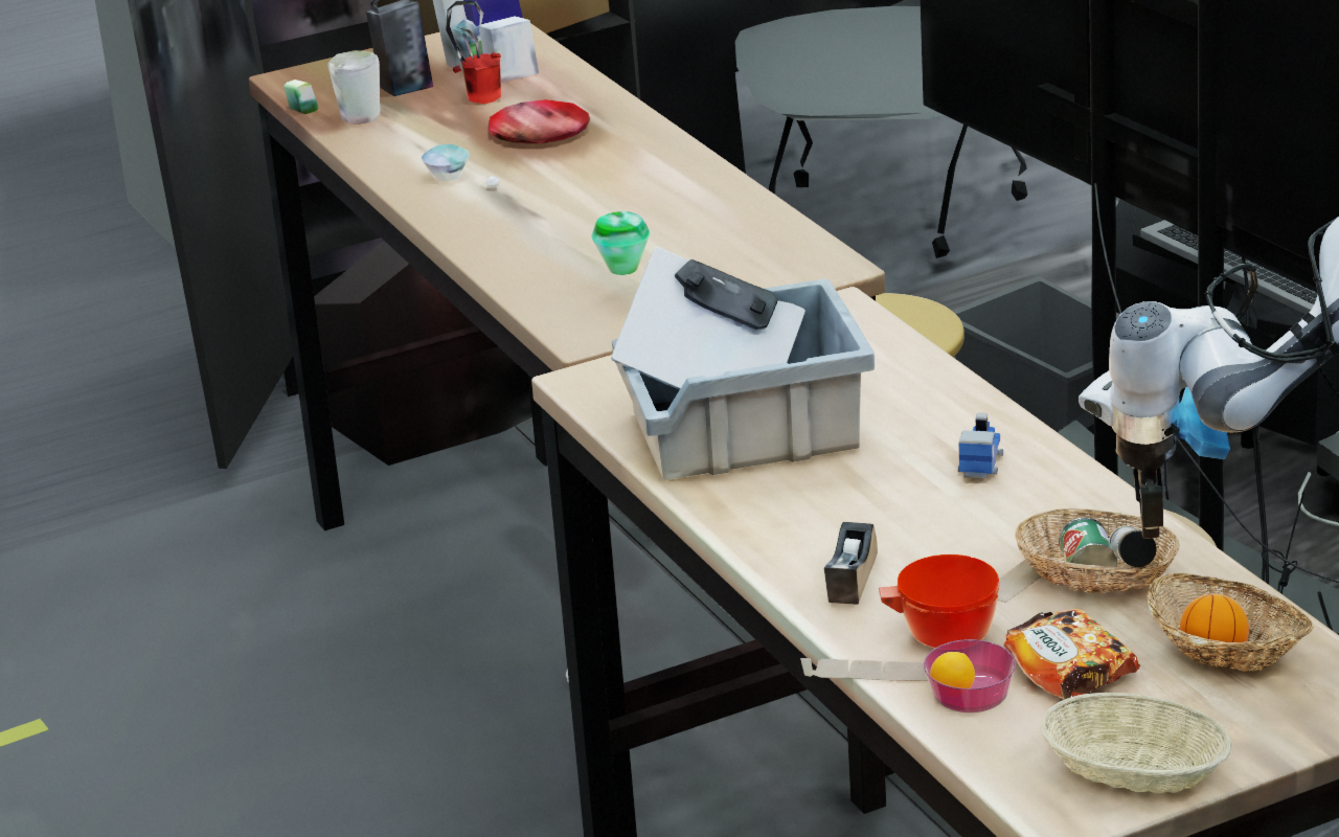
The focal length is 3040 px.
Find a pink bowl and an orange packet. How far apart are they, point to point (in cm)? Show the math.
Pink bowl: pixel (991, 691), depth ≈ 389.7 cm
Orange packet: pixel (1069, 668), depth ≈ 392.2 cm
Gap across the image ≈ 10.7 cm
Depth gap = 392.2 − 389.7 = 2.5 cm
Total distance = √(gap across the image² + depth gap²) = √(10.7² + 2.5²) = 11.0 cm
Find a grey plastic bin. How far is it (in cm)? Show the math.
Pixel: (733, 409)
Edges: (641, 430), (870, 346)
Size in the image = √((870 − 641)² + (430 − 346)²) = 244 px
Actual size ≈ 36.1 cm
Depth = focal length × actual size ÷ size in the image = 3040 × 36.1 ÷ 244 = 449.8 cm
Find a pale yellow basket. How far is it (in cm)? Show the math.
Pixel: (1128, 770)
Edges: (1041, 724), (1224, 759)
Size in the image = √((1224 − 1041)² + (759 − 724)²) = 186 px
Actual size ≈ 23.6 cm
Depth = focal length × actual size ÷ size in the image = 3040 × 23.6 ÷ 186 = 385.7 cm
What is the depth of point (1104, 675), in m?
3.927
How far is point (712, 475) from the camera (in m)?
4.529
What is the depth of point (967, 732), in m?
3.887
